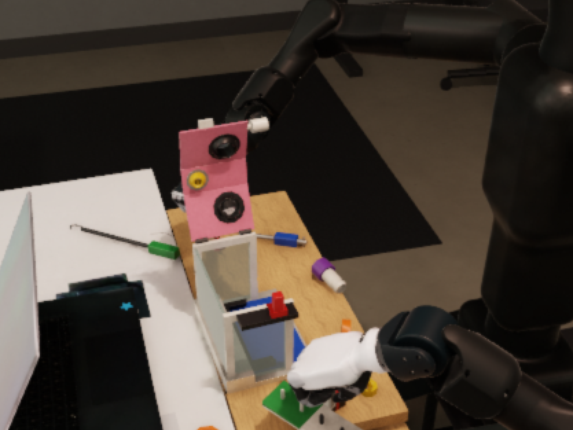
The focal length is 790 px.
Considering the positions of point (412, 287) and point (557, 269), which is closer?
point (557, 269)

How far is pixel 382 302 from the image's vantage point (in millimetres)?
2481

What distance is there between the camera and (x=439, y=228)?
281.8 cm

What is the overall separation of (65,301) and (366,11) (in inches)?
28.37

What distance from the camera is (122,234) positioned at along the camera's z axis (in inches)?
59.68

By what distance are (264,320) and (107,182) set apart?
715 millimetres

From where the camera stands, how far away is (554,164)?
1088 millimetres

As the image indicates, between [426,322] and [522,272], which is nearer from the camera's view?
[426,322]

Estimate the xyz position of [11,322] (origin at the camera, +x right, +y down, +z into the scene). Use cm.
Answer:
(-38.2, 14.9, 107.7)

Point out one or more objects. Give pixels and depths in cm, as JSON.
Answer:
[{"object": "laptop", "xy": [40, 368], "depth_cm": 119.4}, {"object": "house-shaped box", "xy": [239, 349], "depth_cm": 114.3}, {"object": "hollow tube", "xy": [330, 276], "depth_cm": 136.7}, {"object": "hook", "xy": [161, 247], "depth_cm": 144.2}]

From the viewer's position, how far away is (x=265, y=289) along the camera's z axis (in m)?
1.38

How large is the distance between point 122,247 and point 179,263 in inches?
4.77

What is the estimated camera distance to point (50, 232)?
151.9 centimetres

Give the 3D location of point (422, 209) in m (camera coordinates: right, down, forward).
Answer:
(0.500, -0.019, 2.920)

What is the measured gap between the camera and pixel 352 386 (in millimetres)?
1027

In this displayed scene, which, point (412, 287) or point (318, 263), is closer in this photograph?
point (318, 263)

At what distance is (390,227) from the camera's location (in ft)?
9.23

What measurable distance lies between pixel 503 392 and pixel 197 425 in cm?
46.3
